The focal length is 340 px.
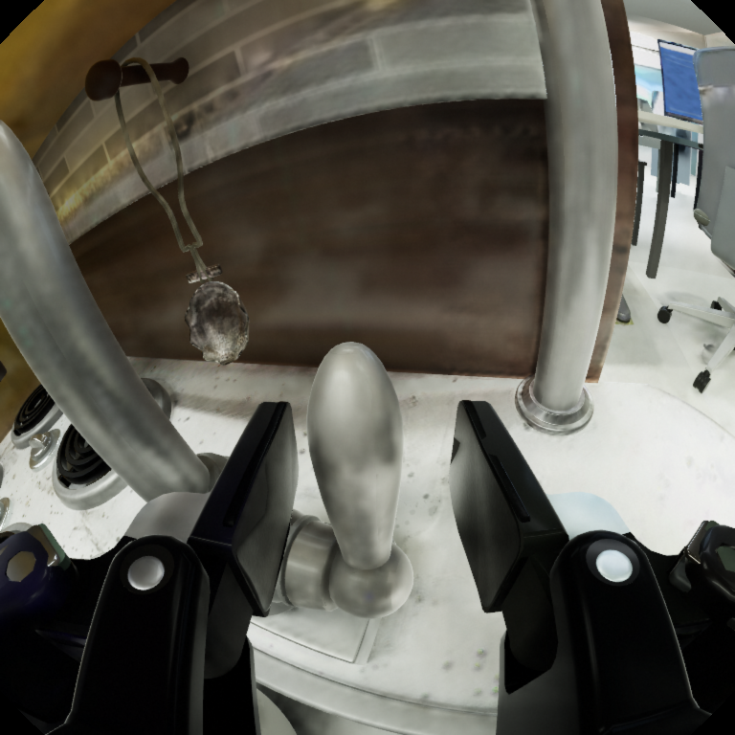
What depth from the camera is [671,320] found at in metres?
0.969

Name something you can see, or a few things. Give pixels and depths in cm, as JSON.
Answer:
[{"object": "tap lever", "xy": [352, 402], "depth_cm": 6.2}, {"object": "hanging ornament", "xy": [221, 325], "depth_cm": 15.4}]

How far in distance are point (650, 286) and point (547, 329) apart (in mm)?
1664

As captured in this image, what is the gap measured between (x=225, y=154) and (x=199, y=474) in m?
0.132

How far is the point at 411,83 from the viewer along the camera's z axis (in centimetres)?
8.5

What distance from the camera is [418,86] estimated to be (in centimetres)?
8.5

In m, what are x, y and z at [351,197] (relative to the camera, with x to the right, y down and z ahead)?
(-0.007, -0.080, 0.144)

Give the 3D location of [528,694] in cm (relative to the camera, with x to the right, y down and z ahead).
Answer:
(1.8, 3.6, 2.1)

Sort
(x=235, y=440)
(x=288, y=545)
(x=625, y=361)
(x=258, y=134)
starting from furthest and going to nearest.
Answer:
(x=625, y=361), (x=235, y=440), (x=258, y=134), (x=288, y=545)

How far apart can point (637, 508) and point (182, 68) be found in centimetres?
28.0

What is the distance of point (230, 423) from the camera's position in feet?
0.672

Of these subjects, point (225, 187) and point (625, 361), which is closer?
point (225, 187)

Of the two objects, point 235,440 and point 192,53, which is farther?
point 235,440

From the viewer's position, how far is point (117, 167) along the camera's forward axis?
13.4 centimetres

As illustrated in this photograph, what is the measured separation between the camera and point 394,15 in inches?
2.68

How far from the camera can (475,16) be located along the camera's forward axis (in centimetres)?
6.2

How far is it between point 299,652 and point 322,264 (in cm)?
18.4

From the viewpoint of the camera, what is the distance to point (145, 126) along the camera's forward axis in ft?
0.376
